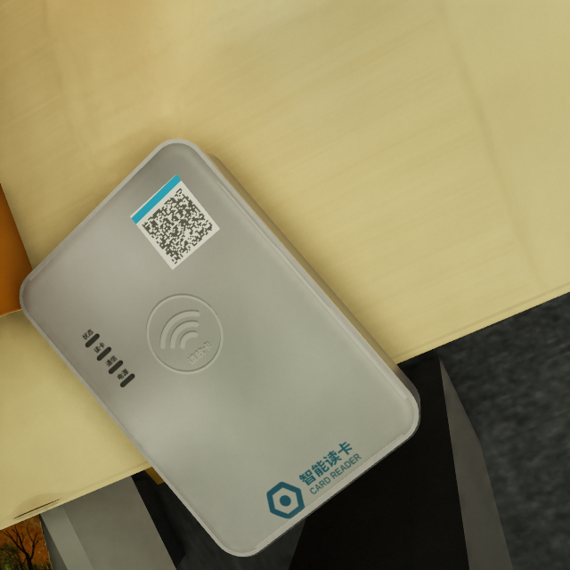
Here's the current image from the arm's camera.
[request] Does the flat box at (x=157, y=299) have a width larger than 20cm?
[reply] No
[request] How big is the flat box at (x=157, y=299) along its longest side?
[reply] 12.4cm
